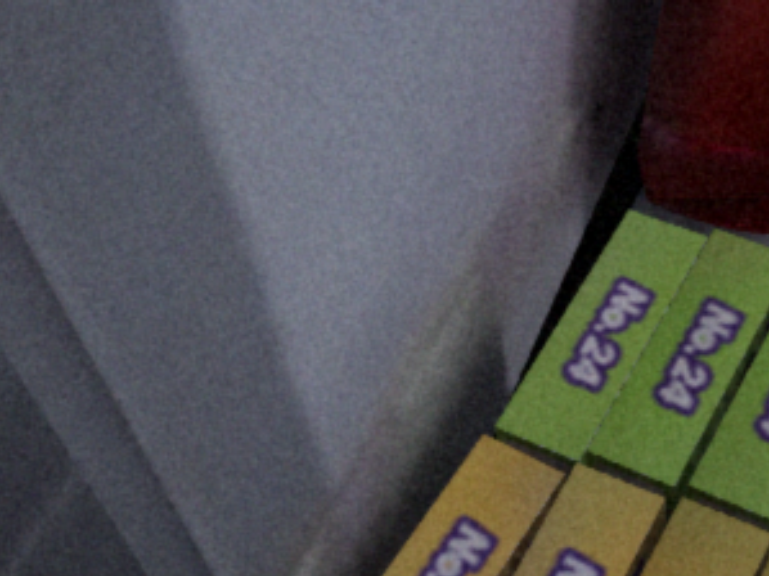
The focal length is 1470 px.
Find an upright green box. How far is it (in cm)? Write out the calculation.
Pixel: (605, 330)
Edges: (563, 316), (639, 359)
Size in pixels = √((639 − 563)² + (359 − 316)²) = 87 px
Real size ≈ 2.0 cm
Depth = focal length × real size / size in pixels = 1470 × 2.0 / 87 = 33.8 cm
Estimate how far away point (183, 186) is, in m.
0.212
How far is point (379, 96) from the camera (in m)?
0.271
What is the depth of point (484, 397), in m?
0.391
